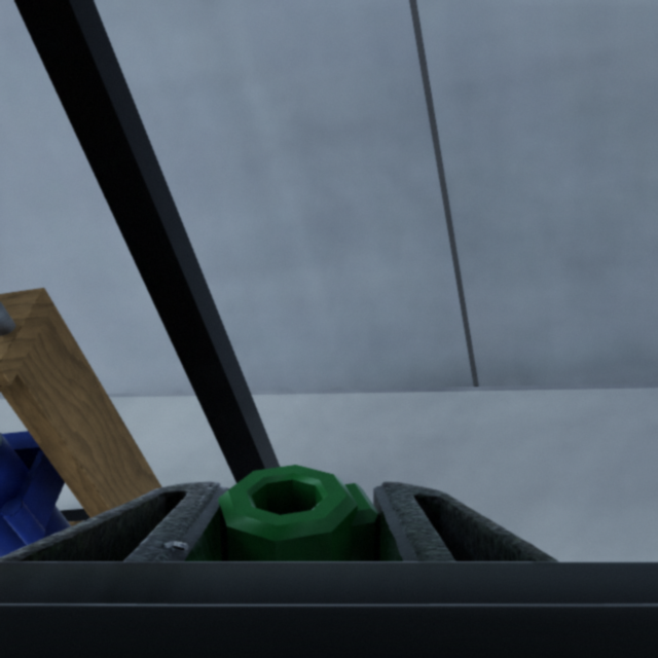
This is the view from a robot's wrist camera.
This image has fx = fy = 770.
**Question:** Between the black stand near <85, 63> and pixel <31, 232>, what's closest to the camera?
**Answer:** The black stand near <85, 63>.

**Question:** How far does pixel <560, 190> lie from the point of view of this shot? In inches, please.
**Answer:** 17in.

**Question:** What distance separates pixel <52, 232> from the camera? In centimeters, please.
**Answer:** 52cm.

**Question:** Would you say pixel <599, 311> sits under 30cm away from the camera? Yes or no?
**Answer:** No.

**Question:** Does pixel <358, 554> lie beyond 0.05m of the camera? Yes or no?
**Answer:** Yes.

